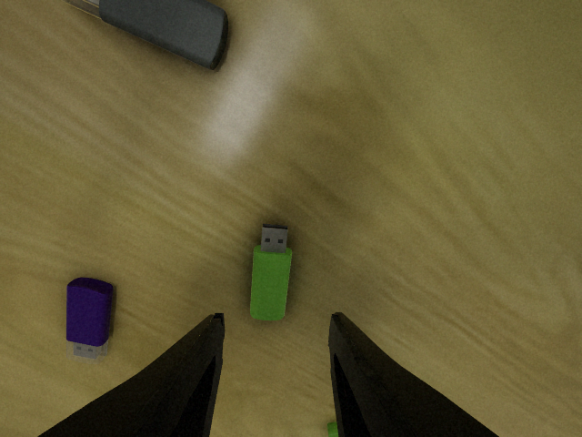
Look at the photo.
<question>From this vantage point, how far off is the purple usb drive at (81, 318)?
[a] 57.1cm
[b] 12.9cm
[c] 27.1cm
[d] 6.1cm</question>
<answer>[b] 12.9cm</answer>
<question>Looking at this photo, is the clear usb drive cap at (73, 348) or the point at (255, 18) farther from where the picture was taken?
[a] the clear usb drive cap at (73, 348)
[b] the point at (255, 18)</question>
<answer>[a] the clear usb drive cap at (73, 348)</answer>
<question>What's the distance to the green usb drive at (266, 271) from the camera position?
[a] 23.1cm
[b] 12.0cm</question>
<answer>[b] 12.0cm</answer>
